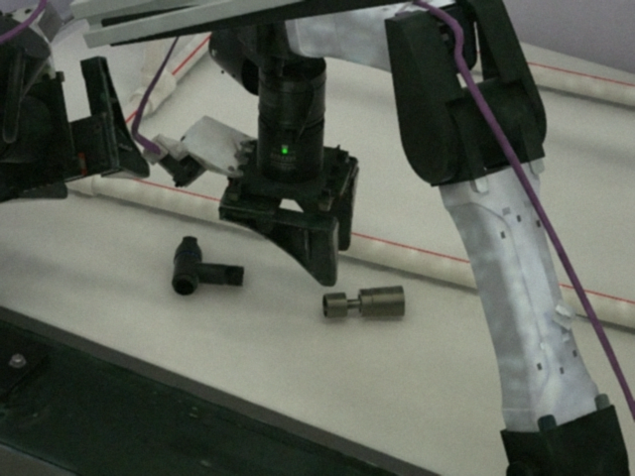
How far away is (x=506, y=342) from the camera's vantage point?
1.638 metres

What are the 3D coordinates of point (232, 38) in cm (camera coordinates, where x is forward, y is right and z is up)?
(189.2, -7.3, 17.3)

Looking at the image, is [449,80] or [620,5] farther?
[620,5]

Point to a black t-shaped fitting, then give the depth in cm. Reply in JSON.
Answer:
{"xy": [191, 259], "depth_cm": 203.4}

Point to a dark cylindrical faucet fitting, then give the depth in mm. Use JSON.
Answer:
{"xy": [379, 304], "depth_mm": 1989}

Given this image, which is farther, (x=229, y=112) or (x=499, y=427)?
(x=229, y=112)

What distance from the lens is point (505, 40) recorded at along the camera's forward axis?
162.9cm

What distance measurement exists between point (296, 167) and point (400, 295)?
0.183 m

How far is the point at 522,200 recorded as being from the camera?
1622mm

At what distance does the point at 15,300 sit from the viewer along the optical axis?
6.608 feet

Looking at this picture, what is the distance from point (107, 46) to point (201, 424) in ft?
2.209

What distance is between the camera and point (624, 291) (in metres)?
2.051

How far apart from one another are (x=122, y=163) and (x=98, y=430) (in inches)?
9.41

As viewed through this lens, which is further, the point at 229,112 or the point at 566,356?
the point at 229,112

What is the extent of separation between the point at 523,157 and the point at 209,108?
28.98 inches

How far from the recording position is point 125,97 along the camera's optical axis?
7.623 ft

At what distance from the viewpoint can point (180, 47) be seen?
241.7 cm

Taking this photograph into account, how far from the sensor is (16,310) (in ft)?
6.567

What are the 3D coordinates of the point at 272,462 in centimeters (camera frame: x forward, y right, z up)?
(183.0, -3.8, -18.8)
